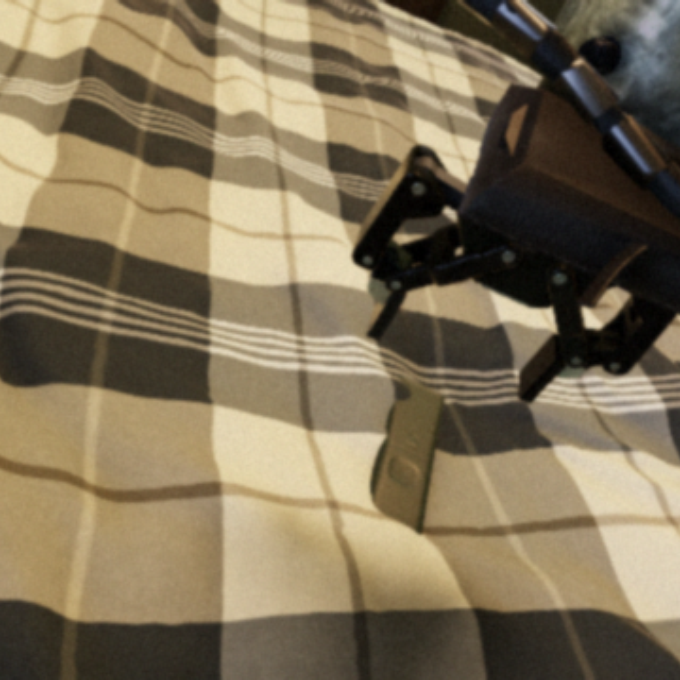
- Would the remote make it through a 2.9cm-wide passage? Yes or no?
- No
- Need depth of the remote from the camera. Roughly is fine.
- 51cm
